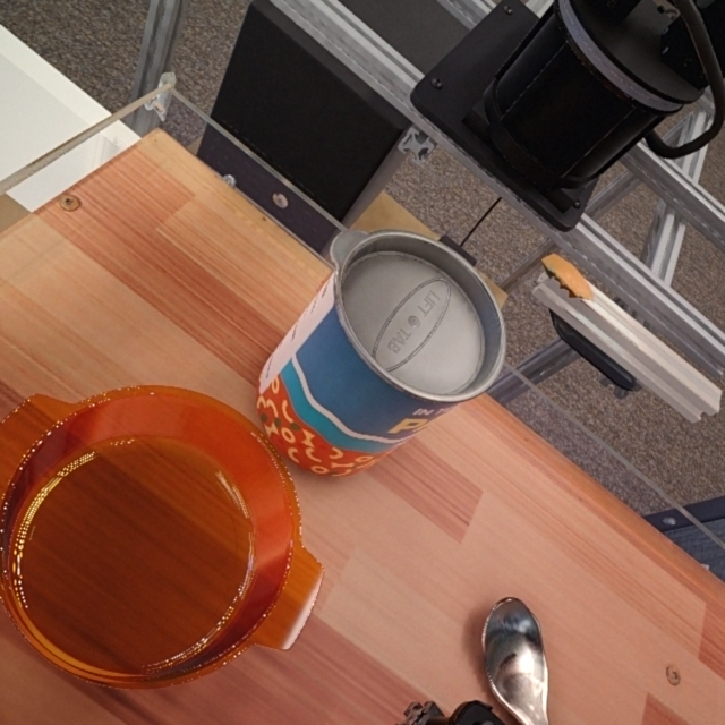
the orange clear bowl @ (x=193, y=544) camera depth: 222mm
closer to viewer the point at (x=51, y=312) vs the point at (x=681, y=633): The point at (x=51, y=312)
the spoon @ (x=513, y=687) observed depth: 252mm
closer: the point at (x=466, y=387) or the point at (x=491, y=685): The point at (x=466, y=387)
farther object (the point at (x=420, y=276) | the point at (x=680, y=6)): The point at (x=680, y=6)
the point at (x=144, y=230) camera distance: 272mm
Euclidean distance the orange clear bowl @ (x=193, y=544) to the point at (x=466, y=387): 107mm
